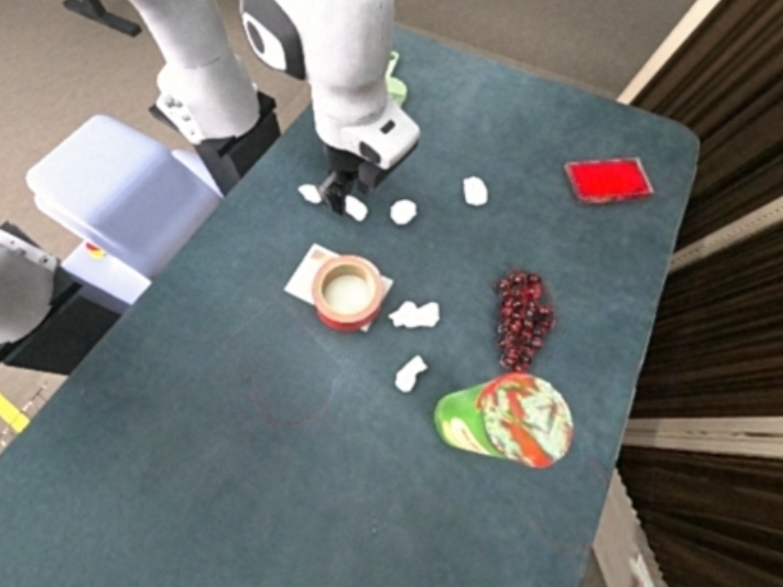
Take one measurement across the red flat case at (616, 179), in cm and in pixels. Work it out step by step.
Real span ≈ 13.3 cm
Edges: (570, 183), (647, 177)
Span in the image = √((647 − 570)² + (183 − 177)²) = 77 px
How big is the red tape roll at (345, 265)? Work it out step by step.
Real span ≈ 11.1 cm
Edges: (347, 255), (347, 329)
Span in the image = 329 − 255 = 74 px
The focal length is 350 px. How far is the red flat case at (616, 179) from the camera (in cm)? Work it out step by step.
Distance from the camera = focal length × real span / span in the image = 350 × 13.3 / 77 = 60.5 cm
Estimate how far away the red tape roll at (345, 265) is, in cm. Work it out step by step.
Distance from the camera = focal length × real span / span in the image = 350 × 11.1 / 74 = 52.5 cm
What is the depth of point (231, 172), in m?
0.750
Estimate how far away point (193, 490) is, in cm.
45.2
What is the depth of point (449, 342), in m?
0.516
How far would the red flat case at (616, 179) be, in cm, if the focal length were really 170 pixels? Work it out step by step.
Distance from the camera = focal length × real span / span in the image = 170 × 13.3 / 77 = 29.4 cm
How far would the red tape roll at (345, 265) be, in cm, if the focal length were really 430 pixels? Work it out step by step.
Distance from the camera = focal length × real span / span in the image = 430 × 11.1 / 74 = 64.5 cm
